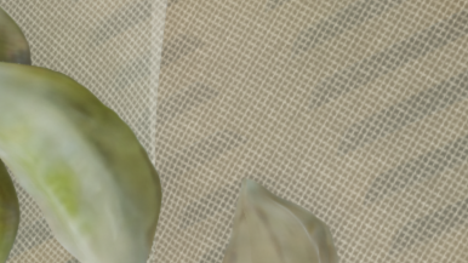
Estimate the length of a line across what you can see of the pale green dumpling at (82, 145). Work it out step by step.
Real span ≈ 3.1 cm
Edge pixels: (25, 190), (119, 117)
Span in pixels = √((119 − 25)² + (190 − 117)²) = 119 px
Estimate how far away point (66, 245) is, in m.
0.124
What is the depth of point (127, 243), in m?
0.112
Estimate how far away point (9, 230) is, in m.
0.132
